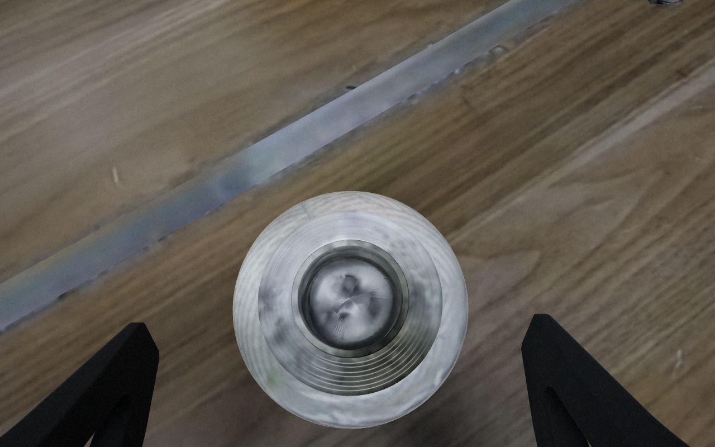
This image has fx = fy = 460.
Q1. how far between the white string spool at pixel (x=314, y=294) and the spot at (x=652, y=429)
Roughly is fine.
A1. 0.06 m

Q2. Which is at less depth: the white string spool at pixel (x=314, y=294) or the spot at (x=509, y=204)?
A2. The closer one is the white string spool at pixel (x=314, y=294).

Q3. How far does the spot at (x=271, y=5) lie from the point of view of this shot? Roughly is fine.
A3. Somewhere near 0.24 m.

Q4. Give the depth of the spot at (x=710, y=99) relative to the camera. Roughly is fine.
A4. Its depth is about 0.22 m.

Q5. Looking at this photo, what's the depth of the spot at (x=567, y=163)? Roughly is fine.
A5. Maybe 0.21 m.

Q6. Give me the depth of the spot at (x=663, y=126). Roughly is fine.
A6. 0.22 m, roughly.

